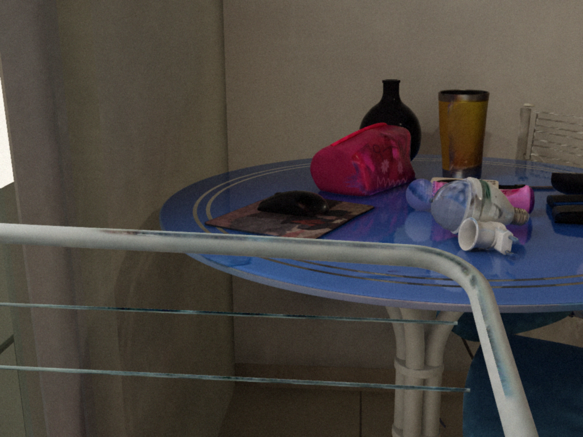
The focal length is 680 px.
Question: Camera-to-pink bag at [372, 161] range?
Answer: The camera is 1174 millimeters from the pink bag at [372, 161].

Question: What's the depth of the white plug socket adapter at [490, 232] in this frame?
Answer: It's 873 millimeters away.

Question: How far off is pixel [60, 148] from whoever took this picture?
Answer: Pixel [60, 148] sits about 957 millimeters away.

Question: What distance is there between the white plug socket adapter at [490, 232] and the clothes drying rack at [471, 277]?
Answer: Straight line: 432 millimeters.

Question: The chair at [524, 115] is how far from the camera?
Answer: Somewhere near 1686 millimeters.

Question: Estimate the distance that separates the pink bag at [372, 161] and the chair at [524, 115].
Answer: About 689 millimeters apart.

